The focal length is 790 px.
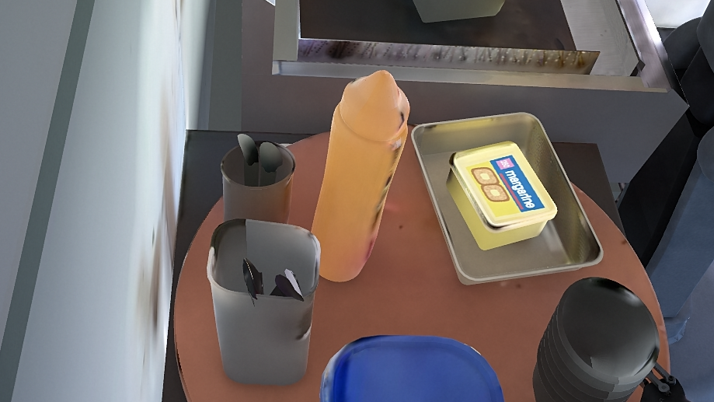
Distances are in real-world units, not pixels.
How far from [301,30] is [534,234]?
17.11 inches

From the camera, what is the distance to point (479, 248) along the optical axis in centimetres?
102.3

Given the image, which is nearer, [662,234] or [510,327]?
[510,327]

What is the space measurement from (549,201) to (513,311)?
0.493ft

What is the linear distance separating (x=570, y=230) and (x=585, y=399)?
1.032 feet

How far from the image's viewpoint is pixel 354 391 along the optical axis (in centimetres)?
69.3

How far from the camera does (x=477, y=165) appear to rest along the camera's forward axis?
1035 mm

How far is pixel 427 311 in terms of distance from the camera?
0.960 metres

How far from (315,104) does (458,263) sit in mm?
318

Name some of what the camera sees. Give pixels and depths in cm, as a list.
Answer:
- black utensil (252,282): 73.0 cm
- orange bottle (357,169): 81.0 cm

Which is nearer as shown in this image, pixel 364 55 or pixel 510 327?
pixel 510 327

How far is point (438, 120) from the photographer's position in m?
1.153

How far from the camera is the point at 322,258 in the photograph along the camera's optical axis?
939 millimetres

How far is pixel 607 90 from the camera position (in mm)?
1124

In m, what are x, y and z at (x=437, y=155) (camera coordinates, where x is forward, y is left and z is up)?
(1.111, -0.113, 0.064)

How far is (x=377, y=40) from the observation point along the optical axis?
45.04 inches

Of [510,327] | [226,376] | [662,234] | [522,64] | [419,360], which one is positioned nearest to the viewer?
[419,360]

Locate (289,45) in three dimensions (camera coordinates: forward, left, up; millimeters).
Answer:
(1098, 93, 214)
